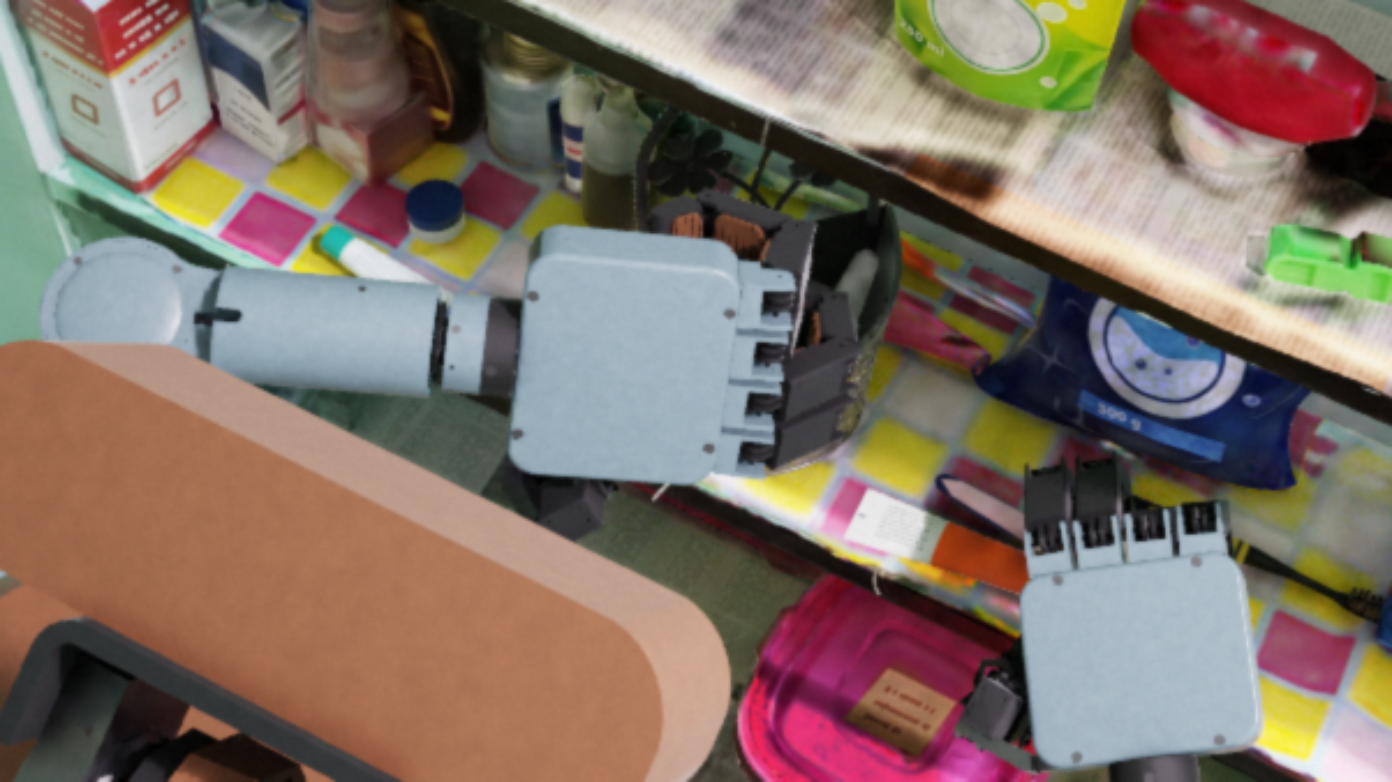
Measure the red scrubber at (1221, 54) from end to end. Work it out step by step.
True size ≈ 10.9 cm
Edges: (1133, 17), (1368, 118)
Size in pixels = √((1368 - 1133)² + (118 - 17)²) = 256 px
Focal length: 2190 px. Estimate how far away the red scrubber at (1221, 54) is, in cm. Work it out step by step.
Distance from the camera = focal length · true size / size in pixels = 2190 · 10.9 / 256 = 93.2 cm
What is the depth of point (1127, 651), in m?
1.033
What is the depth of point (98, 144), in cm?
124.6
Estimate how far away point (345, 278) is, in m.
0.919
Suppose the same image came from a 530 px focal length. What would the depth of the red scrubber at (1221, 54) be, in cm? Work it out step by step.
Distance from the camera = focal length · true size / size in pixels = 530 · 10.9 / 256 = 22.6 cm
